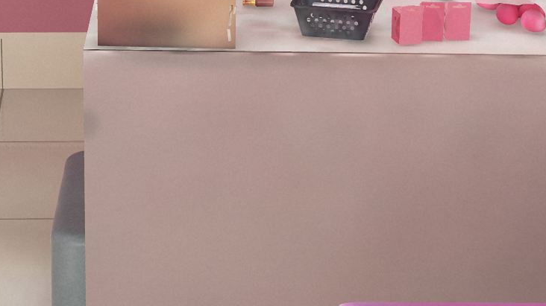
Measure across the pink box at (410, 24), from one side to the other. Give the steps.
Real span ≈ 5.7 cm
Opposite edges: (391, 24), (422, 25)
Span in the image = √((422 - 391)² + (25 - 24)²) = 31 px
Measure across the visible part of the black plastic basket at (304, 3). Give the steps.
Real span ≈ 14.5 cm
Opposite edges: (294, 10), (374, 16)
Span in the image = √((374 - 294)² + (16 - 10)²) = 80 px
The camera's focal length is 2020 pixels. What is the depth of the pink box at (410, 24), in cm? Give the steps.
Distance = focal length × real span / span in the image = 2020 × 5.7 / 31 = 371.4 cm
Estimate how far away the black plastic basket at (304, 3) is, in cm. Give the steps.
Distance = focal length × real span / span in the image = 2020 × 14.5 / 80 = 366.1 cm
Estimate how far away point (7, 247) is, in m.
4.685
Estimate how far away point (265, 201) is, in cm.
367.3
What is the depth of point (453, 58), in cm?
358.4
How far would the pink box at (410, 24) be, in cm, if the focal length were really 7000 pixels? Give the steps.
Distance = focal length × real span / span in the image = 7000 × 5.7 / 31 = 1287.1 cm
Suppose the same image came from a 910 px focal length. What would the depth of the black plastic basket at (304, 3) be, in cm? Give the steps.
Distance = focal length × real span / span in the image = 910 × 14.5 / 80 = 164.9 cm
